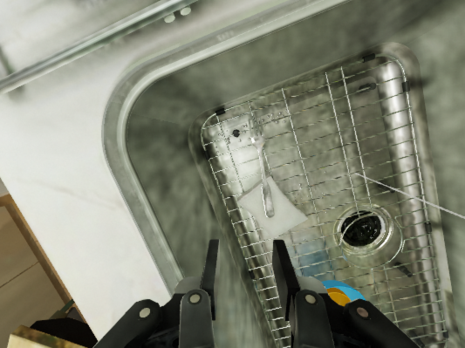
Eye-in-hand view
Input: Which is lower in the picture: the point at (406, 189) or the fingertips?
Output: the fingertips
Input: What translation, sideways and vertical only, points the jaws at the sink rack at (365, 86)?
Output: right: 21.5cm / up: 11.1cm
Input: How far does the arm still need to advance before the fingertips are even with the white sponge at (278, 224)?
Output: roughly 21.5cm
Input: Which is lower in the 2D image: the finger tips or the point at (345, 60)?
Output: the finger tips
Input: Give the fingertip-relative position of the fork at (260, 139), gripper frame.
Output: right: 3.6cm / up: 2.8cm / forward: 23.9cm
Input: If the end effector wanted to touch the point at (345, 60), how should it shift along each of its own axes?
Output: right: 17.4cm / up: 15.1cm / forward: 27.2cm
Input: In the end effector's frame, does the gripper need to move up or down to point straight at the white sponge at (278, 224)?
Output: down
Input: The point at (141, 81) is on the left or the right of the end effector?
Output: left
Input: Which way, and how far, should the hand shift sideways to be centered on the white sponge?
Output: right: 7.4cm
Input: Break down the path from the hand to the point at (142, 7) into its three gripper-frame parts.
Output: left: 6.7cm / up: 14.8cm / forward: 5.4cm
